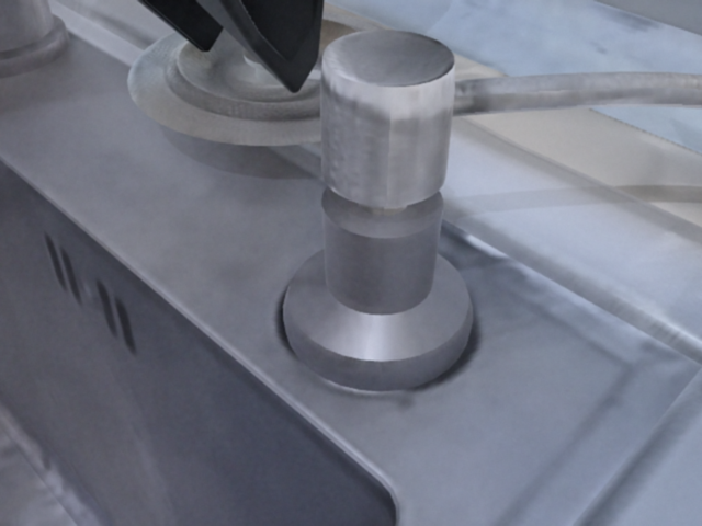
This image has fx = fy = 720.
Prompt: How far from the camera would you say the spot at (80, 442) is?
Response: 310 mm

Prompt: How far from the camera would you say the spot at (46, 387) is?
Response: 310 mm

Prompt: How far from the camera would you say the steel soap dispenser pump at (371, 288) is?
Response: 139 mm

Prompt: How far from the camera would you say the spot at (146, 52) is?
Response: 218 mm

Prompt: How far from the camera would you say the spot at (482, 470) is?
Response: 131 mm

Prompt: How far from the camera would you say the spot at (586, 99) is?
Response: 130 mm

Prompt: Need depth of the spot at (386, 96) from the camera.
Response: 113 mm

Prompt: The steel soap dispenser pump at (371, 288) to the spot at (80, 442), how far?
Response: 220 mm

